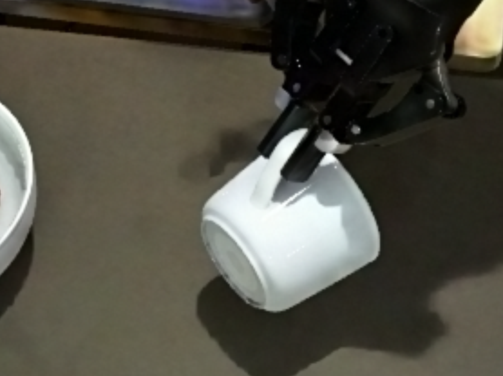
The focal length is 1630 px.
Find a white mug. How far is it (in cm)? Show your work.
Location: (321, 232)
Edge pixels: (244, 169), (330, 284)
Size in pixels = √((330 − 244)² + (284 − 169)²) = 144 px
Actual size ≈ 8.3 cm
Depth = focal length × actual size / size in pixels = 1630 × 8.3 / 144 = 94.0 cm
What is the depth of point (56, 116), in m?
1.111
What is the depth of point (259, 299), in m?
0.947
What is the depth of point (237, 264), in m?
0.946
